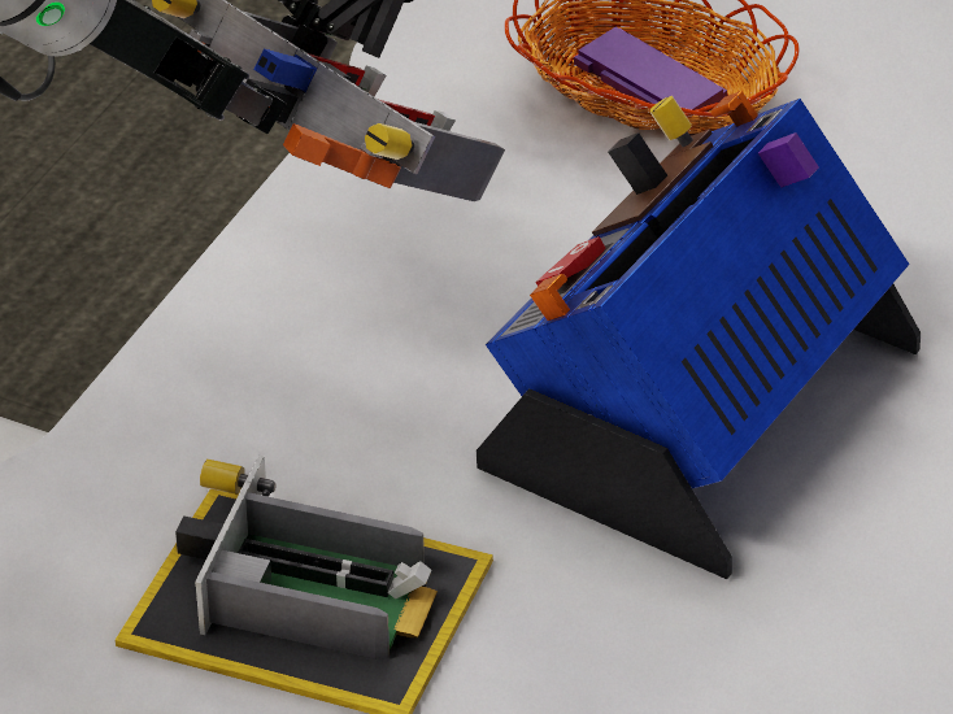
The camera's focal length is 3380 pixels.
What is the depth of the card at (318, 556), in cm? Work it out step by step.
Real size: about 13.3 cm
Edges: (175, 536), (431, 572)
Apparent size = sqrt((431 - 175)^2 + (572 - 536)^2) = 259 px
Depth = focal length * real size / apparent size = 3380 * 13.3 / 259 = 173.6 cm
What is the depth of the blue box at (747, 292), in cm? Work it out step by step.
Real size: about 23.0 cm
Edges: (566, 508), (849, 171)
Apparent size = sqrt((849 - 566)^2 + (508 - 171)^2) = 440 px
Depth = focal length * real size / apparent size = 3380 * 23.0 / 440 = 176.7 cm
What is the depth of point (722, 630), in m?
1.672
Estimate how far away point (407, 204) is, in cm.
191.9
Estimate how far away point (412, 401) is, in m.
1.796
